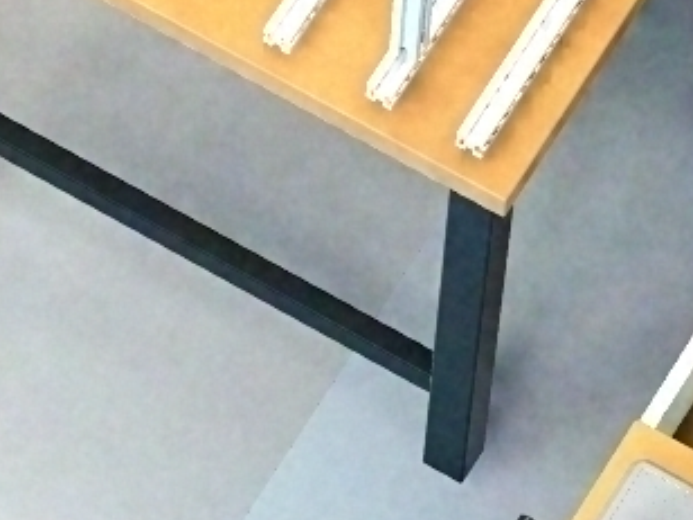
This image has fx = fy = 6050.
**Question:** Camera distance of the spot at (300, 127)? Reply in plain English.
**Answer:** In camera coordinates, the spot at (300, 127) has a depth of 4.65 m.

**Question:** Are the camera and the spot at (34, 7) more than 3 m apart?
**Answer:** yes

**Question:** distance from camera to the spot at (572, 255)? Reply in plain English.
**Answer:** Measured from the camera, the spot at (572, 255) is 4.61 m away.

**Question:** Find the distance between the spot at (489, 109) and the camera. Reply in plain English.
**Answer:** The camera depth at the spot at (489, 109) is 4.05 m.

